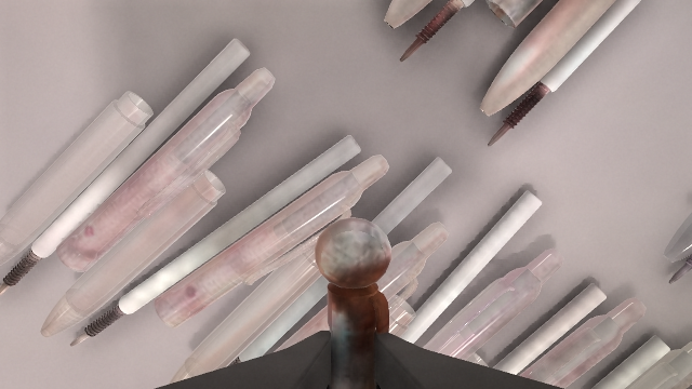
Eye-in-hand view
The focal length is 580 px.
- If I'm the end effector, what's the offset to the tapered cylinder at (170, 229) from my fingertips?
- 5.1 centimetres left / 2.3 centimetres up / 2.9 centimetres forward
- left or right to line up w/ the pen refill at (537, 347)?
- right
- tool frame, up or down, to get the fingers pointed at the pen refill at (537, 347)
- down
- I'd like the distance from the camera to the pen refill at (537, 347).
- 17.8 centimetres
